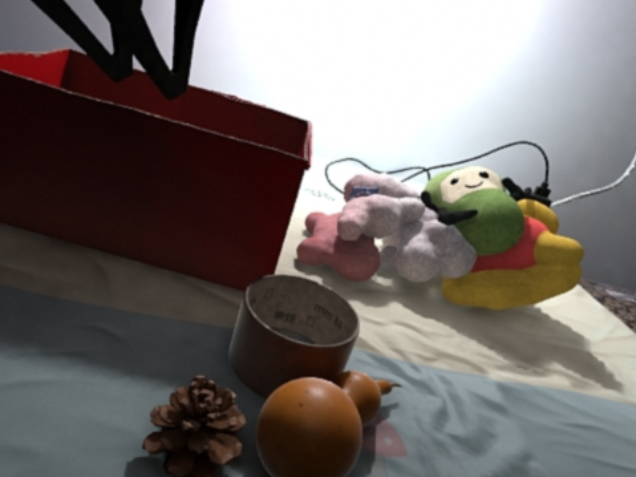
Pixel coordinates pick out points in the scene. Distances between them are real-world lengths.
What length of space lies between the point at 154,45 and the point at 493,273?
380 millimetres

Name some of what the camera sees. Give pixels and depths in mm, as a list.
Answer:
- orange gourd (290, 431): 200 mm
- large red box (219, 156): 323 mm
- green plush toy (491, 206): 432 mm
- brown pine cone (213, 437): 213 mm
- tape roll (268, 300): 320 mm

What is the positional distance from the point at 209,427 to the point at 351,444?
0.225 feet

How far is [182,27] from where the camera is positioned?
0.225 metres

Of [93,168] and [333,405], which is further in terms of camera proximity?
[93,168]

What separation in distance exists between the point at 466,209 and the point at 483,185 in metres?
0.034

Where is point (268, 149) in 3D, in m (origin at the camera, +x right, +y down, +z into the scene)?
(-0.037, -0.067, 0.323)

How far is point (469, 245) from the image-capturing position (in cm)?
44.6

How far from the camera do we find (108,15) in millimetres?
191

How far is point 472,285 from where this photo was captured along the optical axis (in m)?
0.454

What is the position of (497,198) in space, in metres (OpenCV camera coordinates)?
(0.172, -0.039, 0.438)

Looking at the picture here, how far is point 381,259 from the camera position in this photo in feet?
1.609

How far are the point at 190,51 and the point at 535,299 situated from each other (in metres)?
0.394

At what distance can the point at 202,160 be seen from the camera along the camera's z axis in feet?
1.063

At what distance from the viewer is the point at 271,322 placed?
0.332m

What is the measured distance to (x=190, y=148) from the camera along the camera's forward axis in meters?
0.320

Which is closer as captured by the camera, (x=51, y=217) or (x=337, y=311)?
(x=337, y=311)

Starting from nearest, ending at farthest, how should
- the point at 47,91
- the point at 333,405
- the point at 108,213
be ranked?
the point at 333,405, the point at 47,91, the point at 108,213
